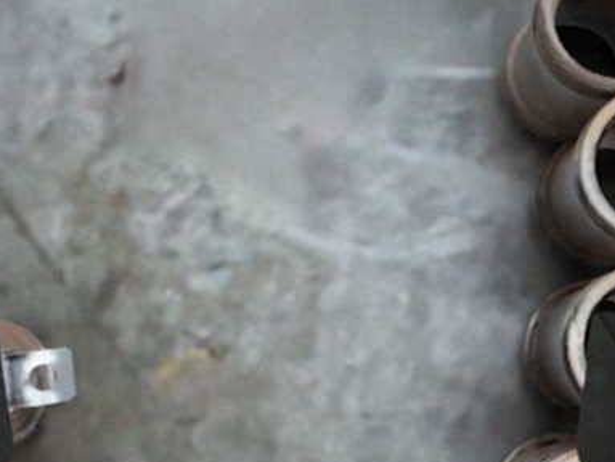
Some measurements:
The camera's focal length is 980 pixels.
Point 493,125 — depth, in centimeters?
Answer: about 43.7 cm
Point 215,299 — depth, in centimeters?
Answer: about 43.1 cm
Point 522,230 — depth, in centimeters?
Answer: about 43.0 cm
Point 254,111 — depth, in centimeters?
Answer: about 44.1 cm
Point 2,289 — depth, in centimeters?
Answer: about 43.4 cm
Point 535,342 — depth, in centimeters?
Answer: about 40.9 cm
